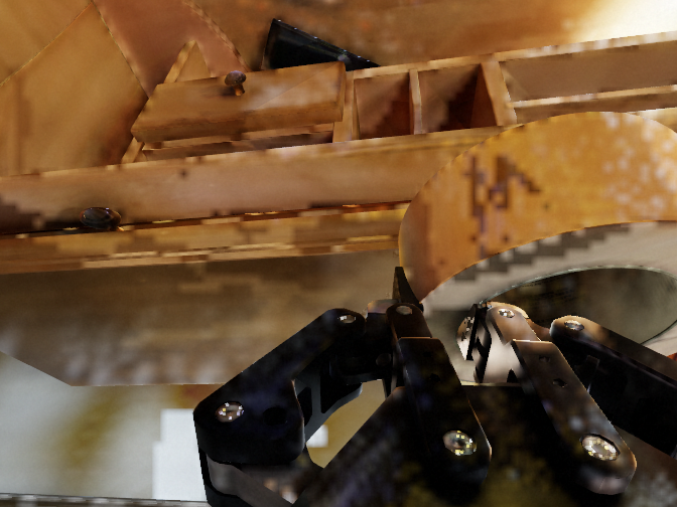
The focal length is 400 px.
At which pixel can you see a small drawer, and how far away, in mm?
[177,112], 413 mm

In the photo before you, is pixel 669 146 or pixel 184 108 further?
pixel 184 108

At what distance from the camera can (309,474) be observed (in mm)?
78

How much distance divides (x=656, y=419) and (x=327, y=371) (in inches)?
3.65

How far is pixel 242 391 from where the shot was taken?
88 millimetres

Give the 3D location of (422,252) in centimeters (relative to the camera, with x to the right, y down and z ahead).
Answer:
(3.0, 0.0, 14.3)

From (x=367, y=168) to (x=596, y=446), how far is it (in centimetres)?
21.5

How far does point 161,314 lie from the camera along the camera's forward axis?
321mm

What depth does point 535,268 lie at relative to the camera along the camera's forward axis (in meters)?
0.119

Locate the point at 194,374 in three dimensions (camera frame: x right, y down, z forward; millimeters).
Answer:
(-155, 132, 423)

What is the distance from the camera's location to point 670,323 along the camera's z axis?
5.67 inches

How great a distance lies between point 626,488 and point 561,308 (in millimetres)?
136

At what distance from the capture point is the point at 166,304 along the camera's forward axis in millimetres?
308

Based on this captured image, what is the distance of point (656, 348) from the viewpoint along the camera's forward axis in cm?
15.8

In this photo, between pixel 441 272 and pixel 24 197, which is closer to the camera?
pixel 441 272

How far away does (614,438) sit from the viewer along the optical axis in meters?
0.071

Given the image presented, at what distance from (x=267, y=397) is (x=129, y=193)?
252mm

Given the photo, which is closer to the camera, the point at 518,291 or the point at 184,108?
the point at 518,291
